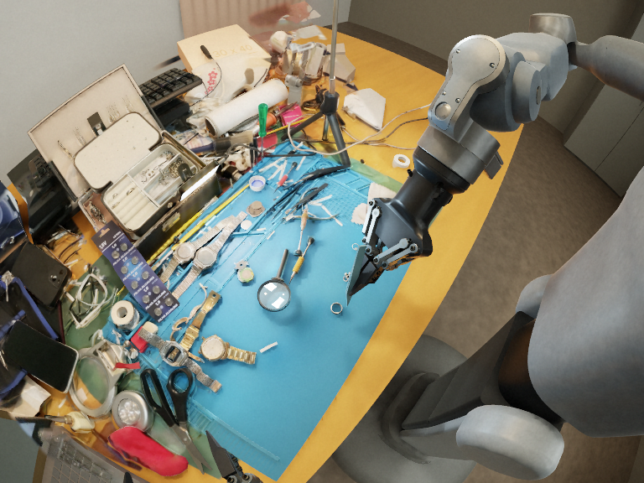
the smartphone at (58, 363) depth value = 302mm
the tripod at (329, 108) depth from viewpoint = 564mm
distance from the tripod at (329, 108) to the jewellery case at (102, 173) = 446mm
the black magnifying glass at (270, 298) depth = 429mm
